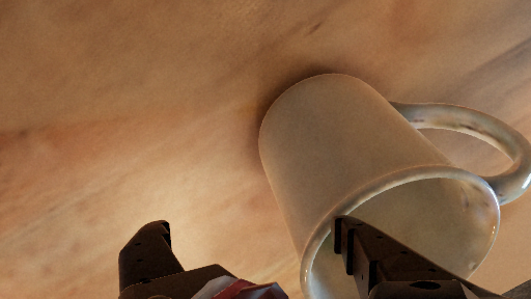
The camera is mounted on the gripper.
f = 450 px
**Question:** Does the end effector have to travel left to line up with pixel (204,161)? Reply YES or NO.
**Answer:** YES

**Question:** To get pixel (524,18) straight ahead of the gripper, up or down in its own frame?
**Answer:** It's up.

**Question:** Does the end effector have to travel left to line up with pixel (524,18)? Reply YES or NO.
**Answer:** NO

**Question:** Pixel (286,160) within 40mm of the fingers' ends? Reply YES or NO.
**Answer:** NO

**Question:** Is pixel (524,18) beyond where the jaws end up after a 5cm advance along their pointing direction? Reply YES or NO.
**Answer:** YES

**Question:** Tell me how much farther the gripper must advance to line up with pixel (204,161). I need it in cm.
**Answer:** 9.9cm from the fingertips.

